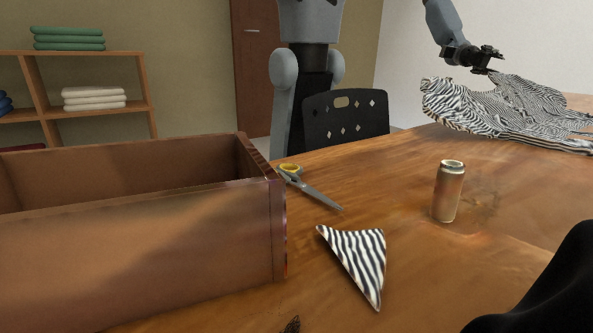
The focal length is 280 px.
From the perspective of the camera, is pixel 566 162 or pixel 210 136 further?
pixel 566 162

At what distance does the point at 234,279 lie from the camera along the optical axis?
186mm

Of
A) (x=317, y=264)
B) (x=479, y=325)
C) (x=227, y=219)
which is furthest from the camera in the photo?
(x=317, y=264)

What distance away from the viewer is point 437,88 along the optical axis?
1.940 ft

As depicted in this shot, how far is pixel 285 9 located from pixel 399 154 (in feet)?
2.360

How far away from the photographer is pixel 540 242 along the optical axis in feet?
0.810

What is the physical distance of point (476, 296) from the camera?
19.1cm

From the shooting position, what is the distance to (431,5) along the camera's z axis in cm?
112.2

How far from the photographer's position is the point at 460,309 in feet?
0.596

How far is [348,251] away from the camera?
0.746 feet

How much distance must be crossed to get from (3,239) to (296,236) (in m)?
0.186

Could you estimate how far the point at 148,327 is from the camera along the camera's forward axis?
0.167 metres

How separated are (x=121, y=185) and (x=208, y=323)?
159mm

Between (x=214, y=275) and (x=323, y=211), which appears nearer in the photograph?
(x=214, y=275)

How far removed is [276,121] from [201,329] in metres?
0.997

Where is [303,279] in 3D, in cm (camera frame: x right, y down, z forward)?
(0.5, 8.3, 20.4)

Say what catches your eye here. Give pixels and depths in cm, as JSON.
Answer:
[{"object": "chair", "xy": [316, 139], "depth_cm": 93.9}, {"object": "small brownish cylinder", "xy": [445, 206], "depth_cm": 26.5}, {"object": "striped fabric triangle", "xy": [367, 243], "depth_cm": 23.8}]

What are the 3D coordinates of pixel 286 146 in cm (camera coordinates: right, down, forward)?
(-3.9, -8.0, 112.8)
